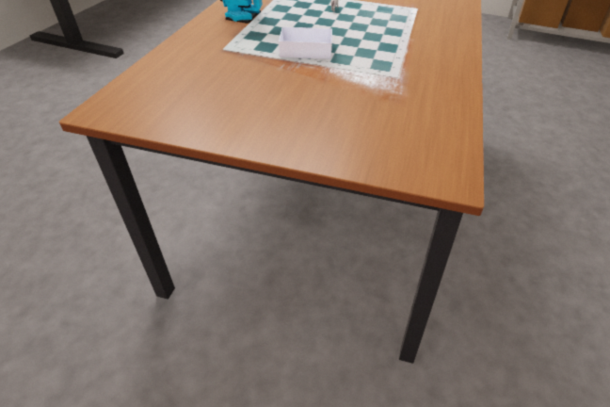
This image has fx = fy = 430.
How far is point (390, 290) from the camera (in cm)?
148.1
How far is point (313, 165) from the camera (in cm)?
86.6
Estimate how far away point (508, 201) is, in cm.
184.1
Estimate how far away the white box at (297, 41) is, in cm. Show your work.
Actual size ≈ 14.4 cm
Endpoints: (278, 41), (331, 43)
Size in the image = √((331 - 278)² + (43 - 41)²) = 53 px
Distance = focal length × actual size / size in the image = 430 × 14.4 / 53 = 116.8 cm
